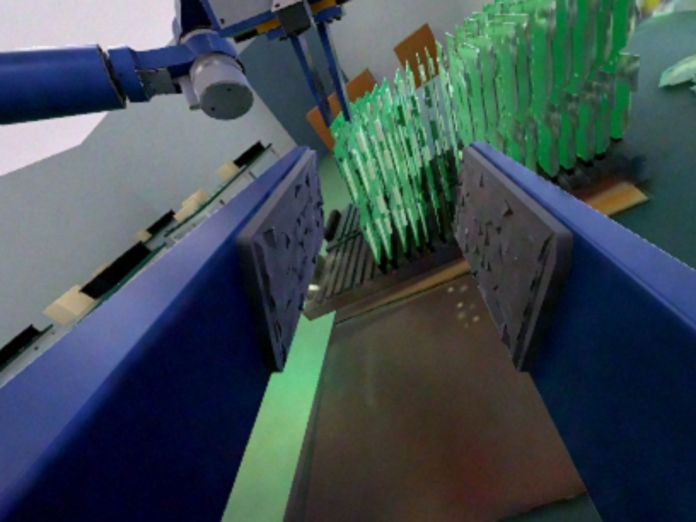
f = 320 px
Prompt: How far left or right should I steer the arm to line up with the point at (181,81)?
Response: 23.5 centimetres left or so.

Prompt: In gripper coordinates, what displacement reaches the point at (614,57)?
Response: It's 20.8 centimetres right, 3.8 centimetres up and 24.8 centimetres forward.

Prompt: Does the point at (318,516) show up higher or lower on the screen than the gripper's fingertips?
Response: The point at (318,516) is lower in the photo.

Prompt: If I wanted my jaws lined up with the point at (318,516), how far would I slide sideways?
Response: For the point at (318,516): 4.6 centimetres left.

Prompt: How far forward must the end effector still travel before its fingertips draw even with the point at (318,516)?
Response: About 2.8 centimetres.

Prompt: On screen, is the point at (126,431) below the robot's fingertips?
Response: Yes.

